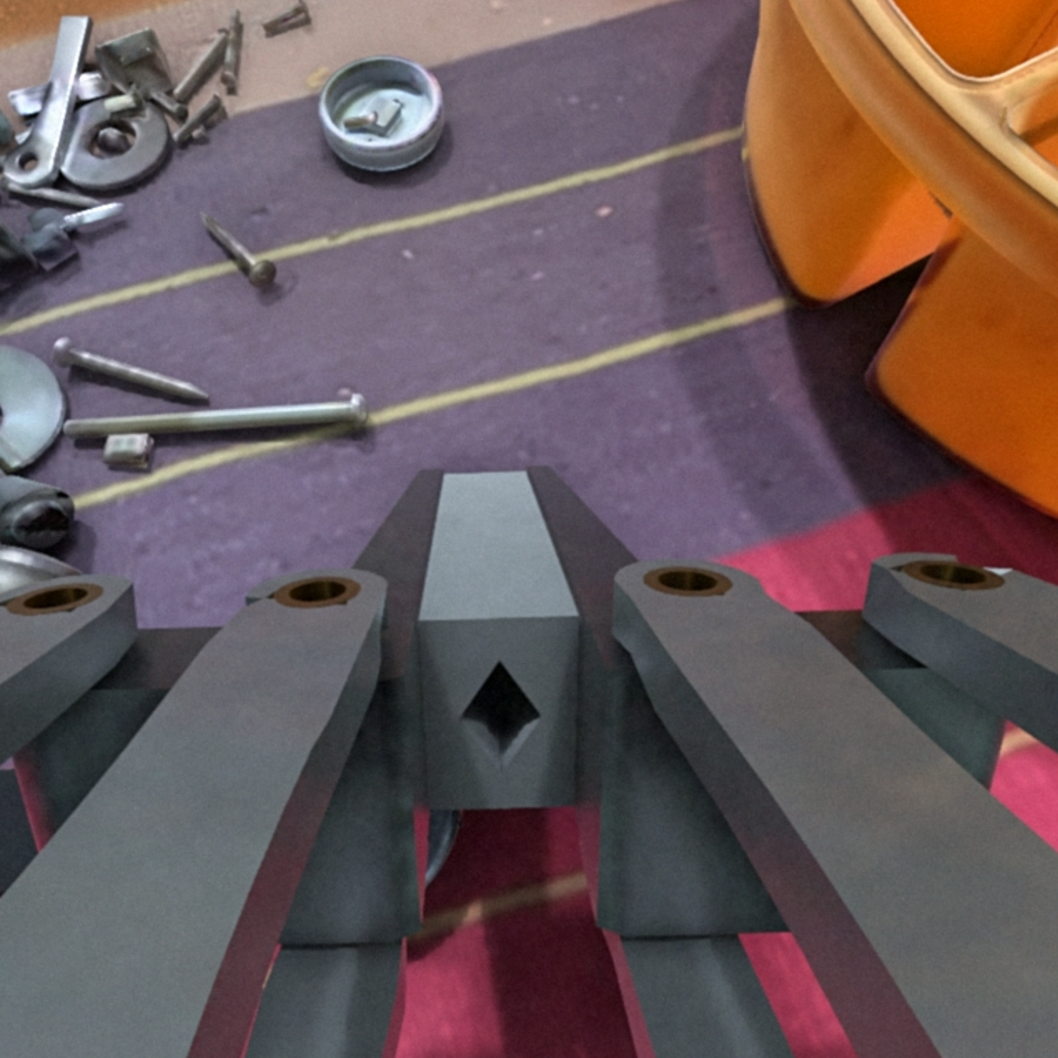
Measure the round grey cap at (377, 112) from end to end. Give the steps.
Physical size ≈ 2.7 cm
Endpoints: (318, 112), (443, 112)
Size in the image = 443 - 318 = 125 px
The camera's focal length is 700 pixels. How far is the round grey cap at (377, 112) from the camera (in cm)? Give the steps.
Distance from the camera = focal length × physical size / size in the image = 700 × 2.7 / 125 = 15.1 cm
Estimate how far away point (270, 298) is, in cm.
14.5
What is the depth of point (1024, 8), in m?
0.136
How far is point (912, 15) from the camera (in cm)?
14.5
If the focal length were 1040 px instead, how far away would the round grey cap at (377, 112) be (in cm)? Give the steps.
Distance from the camera = focal length × physical size / size in the image = 1040 × 2.7 / 125 = 22.5 cm
